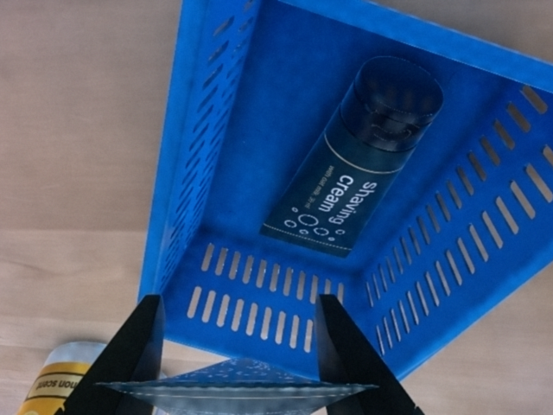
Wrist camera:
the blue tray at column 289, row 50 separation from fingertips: 9.1 cm
